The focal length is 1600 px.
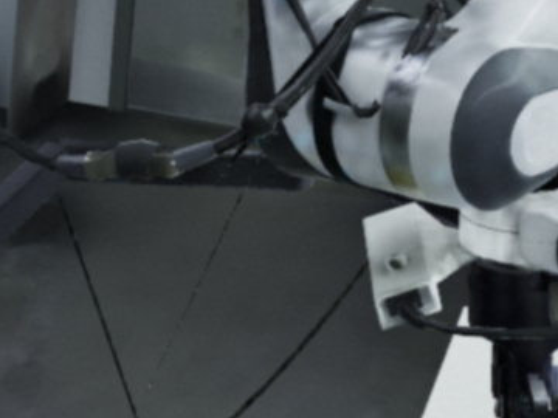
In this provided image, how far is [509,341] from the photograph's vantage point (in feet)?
3.078

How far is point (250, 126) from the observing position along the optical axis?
0.783 metres

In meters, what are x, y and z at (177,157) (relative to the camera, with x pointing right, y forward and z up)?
(-0.050, 0.788, 0.025)

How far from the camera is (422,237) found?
3.101ft

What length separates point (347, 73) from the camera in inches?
33.23

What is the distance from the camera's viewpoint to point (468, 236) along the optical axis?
36.72 inches

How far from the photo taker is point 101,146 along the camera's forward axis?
1.126 m

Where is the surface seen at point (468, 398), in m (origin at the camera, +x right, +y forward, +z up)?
(0.162, 1.355, -0.162)

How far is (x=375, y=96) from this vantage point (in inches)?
32.72

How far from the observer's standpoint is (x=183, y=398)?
9.731 feet

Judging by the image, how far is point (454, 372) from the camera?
140.1cm

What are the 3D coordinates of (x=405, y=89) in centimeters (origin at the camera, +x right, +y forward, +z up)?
(6.5, 82.0, 6.2)
